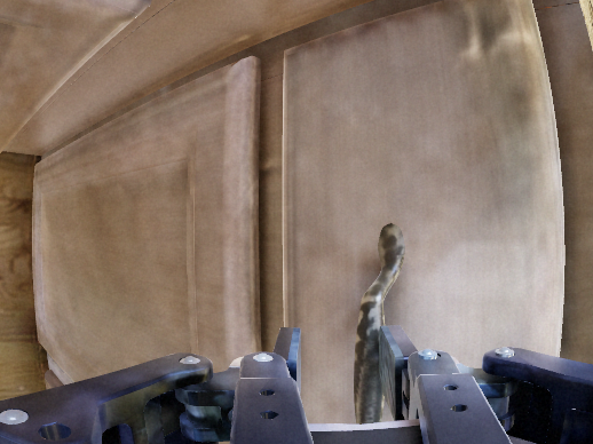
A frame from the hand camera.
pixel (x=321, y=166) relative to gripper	0.006 m to the left, 0.074 m up, 0.044 m forward
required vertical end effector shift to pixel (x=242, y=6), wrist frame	0.167 m up
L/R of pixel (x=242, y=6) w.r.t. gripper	left
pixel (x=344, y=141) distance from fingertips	0.092 m
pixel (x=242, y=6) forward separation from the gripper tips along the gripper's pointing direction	0.049 m
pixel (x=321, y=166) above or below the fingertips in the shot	above
